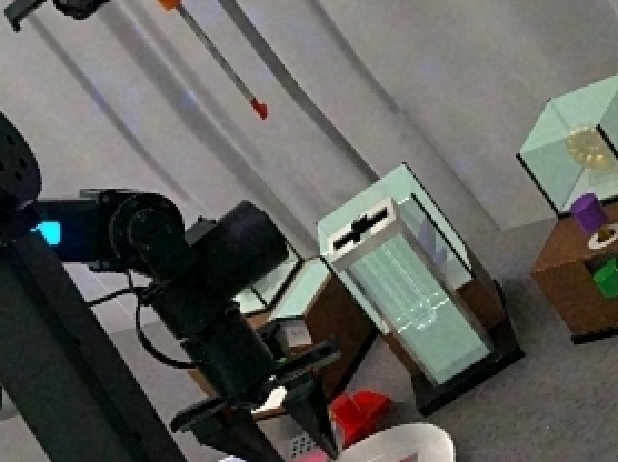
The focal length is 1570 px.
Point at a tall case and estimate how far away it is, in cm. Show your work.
Location: (410, 294)
Endpoints: (359, 193), (482, 383)
Apparent size = √((482 − 359)² + (383 − 193)²) = 226 px
Actual size ≈ 20.6 cm
Depth = focal length × actual size / apparent size = 1570 × 20.6 / 226 = 143.1 cm
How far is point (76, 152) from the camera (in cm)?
194.3
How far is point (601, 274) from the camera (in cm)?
122.6
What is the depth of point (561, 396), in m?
1.272
